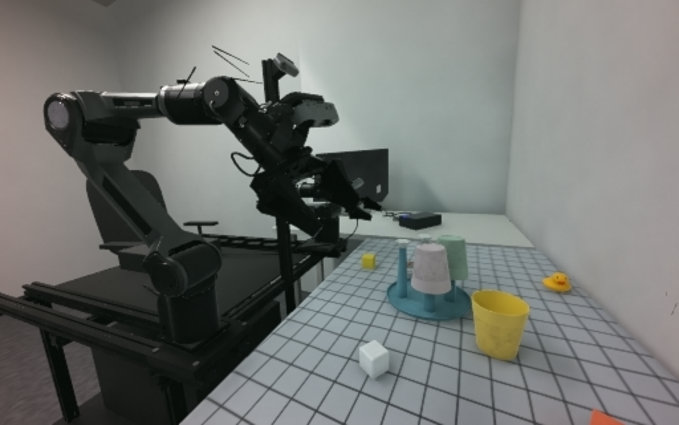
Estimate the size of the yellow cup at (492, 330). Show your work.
True size ~ 10.3 cm
Edges: (486, 354), (503, 292)
Size in the image = sqrt((503 - 486)**2 + (354 - 292)**2) = 64 px
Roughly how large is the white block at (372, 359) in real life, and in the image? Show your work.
True size ~ 4.5 cm
Edges: (362, 366), (387, 350)
Size in the image = sqrt((387 - 362)**2 + (366 - 350)**2) = 30 px
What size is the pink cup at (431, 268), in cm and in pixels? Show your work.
True size ~ 9.7 cm
Edges: (431, 243), (431, 293)
Size in the image = 293 - 243 = 50 px
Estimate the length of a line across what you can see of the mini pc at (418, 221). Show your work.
True size ~ 21.5 cm
Edges: (399, 224), (441, 218)
Size in the image = sqrt((441 - 399)**2 + (224 - 218)**2) = 42 px
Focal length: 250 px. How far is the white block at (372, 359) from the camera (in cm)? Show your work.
Distance = focal length * true size / size in the image = 250 * 4.5 / 30 = 37.5 cm
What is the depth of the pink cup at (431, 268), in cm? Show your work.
Distance = focal length * true size / size in the image = 250 * 9.7 / 50 = 48.5 cm
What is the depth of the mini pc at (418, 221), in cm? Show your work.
Distance = focal length * true size / size in the image = 250 * 21.5 / 42 = 128.0 cm
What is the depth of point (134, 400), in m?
0.788
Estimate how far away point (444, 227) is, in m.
1.219
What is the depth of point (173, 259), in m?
0.372
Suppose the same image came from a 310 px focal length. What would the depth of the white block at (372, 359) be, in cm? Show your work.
Distance = focal length * true size / size in the image = 310 * 4.5 / 30 = 46.5 cm
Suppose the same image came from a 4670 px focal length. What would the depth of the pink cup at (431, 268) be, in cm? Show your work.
Distance = focal length * true size / size in the image = 4670 * 9.7 / 50 = 906.0 cm
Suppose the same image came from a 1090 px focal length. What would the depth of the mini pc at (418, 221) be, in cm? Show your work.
Distance = focal length * true size / size in the image = 1090 * 21.5 / 42 = 558.0 cm
